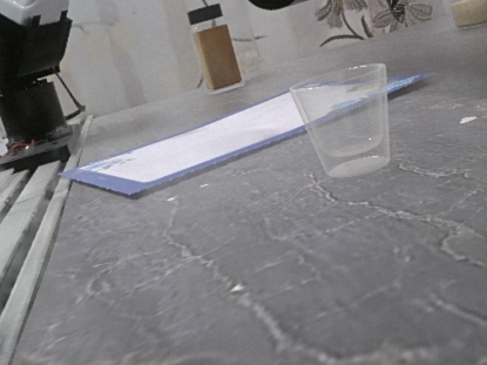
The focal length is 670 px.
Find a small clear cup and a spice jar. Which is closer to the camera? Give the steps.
Small clear cup: pixel (329, 113), depth ~ 29.8 cm
Spice jar: pixel (205, 36), depth ~ 83.0 cm
Comparison: 29.8 < 83.0
Answer: small clear cup
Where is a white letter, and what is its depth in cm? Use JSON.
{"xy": [121, 175], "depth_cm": 45.7}
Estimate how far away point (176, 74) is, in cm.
105.6
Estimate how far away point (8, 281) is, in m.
0.32
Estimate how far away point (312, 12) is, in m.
1.07
